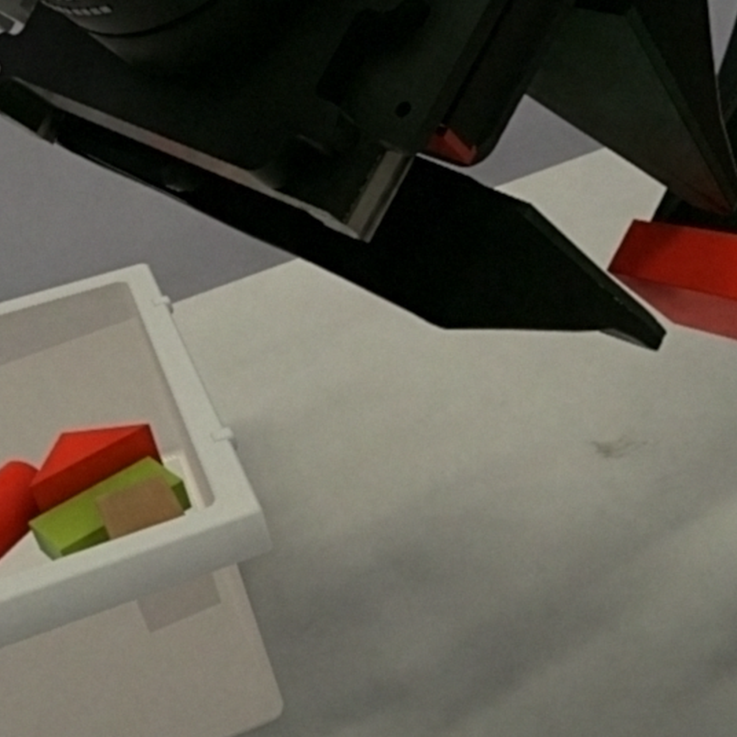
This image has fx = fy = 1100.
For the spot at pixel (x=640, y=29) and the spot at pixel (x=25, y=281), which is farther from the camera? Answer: the spot at pixel (x=25, y=281)
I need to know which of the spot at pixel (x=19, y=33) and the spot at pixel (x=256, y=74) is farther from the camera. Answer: the spot at pixel (x=19, y=33)
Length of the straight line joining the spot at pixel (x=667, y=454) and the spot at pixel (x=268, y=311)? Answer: 9.3 inches
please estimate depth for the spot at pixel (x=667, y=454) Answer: 15.5 inches
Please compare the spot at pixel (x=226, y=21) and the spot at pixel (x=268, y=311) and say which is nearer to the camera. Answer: the spot at pixel (x=226, y=21)
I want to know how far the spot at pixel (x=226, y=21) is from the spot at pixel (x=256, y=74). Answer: 0.3 inches
